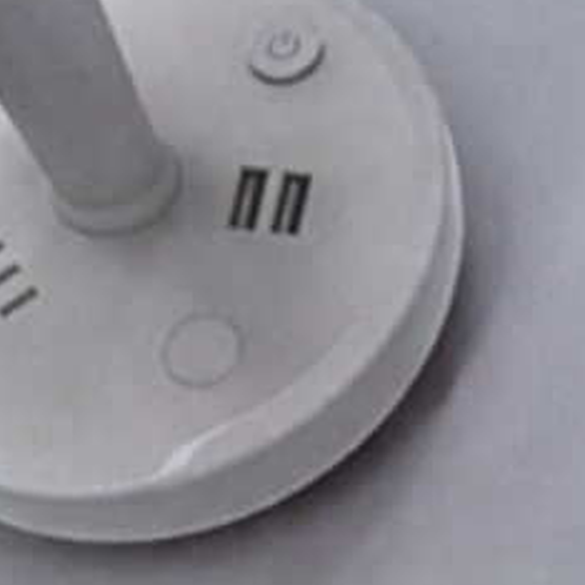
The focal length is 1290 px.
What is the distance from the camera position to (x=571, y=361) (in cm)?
23.3

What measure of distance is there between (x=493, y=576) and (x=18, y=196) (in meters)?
0.107

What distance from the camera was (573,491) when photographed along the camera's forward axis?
8.74 inches

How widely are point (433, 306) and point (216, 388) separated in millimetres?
40

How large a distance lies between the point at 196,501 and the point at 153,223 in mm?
50

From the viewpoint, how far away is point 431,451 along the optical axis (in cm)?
23.0

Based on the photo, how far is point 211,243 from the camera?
22.2 cm

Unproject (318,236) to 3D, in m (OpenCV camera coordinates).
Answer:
(0.004, -0.010, 0.219)

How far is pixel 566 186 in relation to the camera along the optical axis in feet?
0.824

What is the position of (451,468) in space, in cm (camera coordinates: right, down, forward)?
(2.8, 3.1, 22.8)

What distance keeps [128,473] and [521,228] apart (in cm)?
9.2

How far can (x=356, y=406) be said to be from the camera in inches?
8.31

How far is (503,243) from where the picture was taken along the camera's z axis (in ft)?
0.812

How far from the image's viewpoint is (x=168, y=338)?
214 mm
